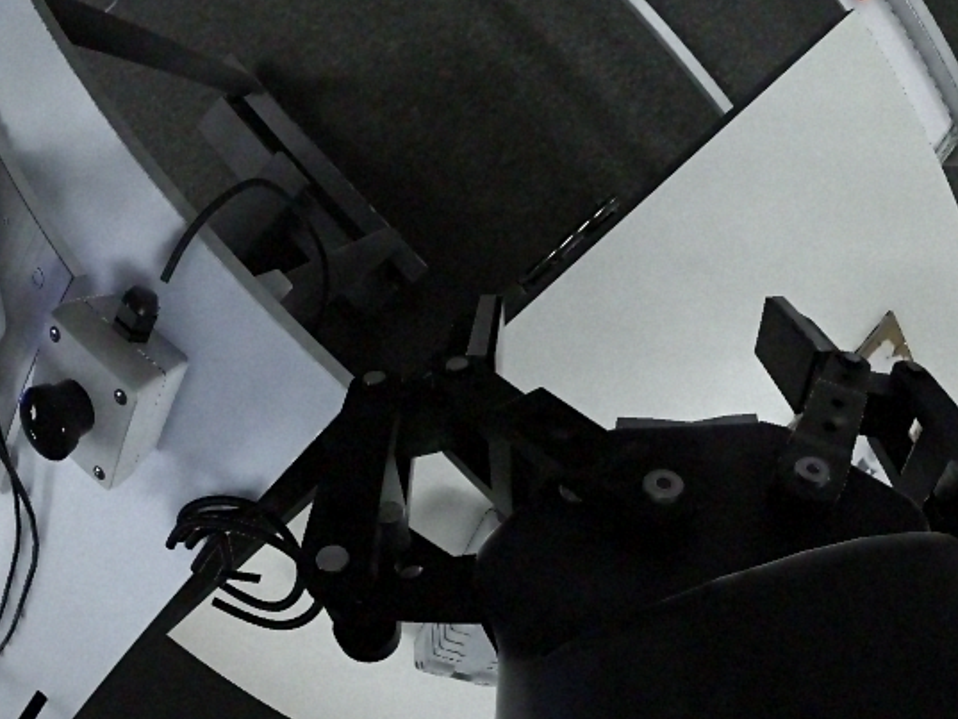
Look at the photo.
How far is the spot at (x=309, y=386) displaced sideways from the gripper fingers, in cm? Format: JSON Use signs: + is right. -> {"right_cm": -15.5}
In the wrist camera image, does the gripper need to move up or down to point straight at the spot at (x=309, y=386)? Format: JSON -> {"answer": "down"}
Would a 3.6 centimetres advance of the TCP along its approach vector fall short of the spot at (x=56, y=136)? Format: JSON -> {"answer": true}
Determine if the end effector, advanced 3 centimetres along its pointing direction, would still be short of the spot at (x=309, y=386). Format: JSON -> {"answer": true}
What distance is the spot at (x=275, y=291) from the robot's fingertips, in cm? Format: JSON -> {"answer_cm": 22.5}
